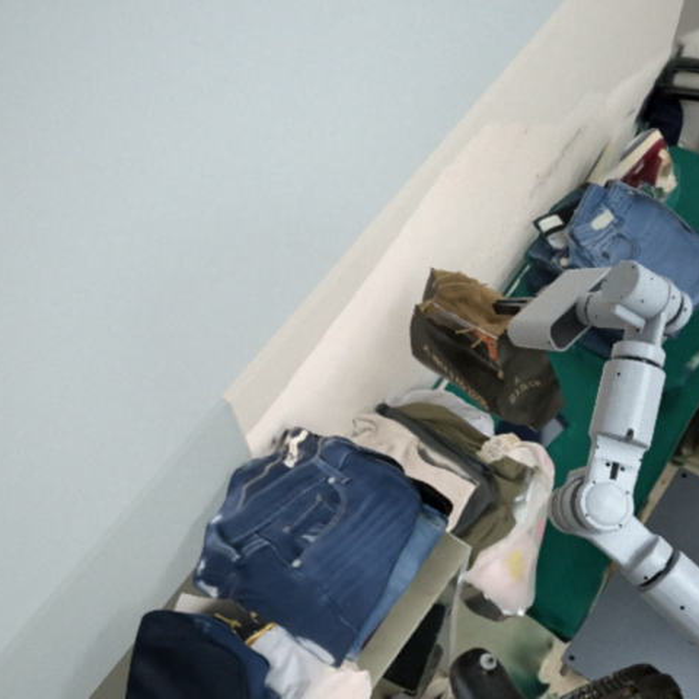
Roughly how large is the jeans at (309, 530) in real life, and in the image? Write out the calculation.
Physical size ≈ 28.5 cm
Endpoints: (258, 622), (356, 447)
Apparent size = √((356 - 258)² + (622 - 447)²) = 201 px
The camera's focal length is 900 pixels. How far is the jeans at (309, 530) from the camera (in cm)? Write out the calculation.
Distance = focal length · physical size / apparent size = 900 · 28.5 / 201 = 127.6 cm
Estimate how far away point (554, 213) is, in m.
1.904
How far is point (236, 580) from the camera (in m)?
1.264
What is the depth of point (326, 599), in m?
1.227
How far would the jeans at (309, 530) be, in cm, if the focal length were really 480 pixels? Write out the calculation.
Distance = focal length · physical size / apparent size = 480 · 28.5 / 201 = 68.1 cm
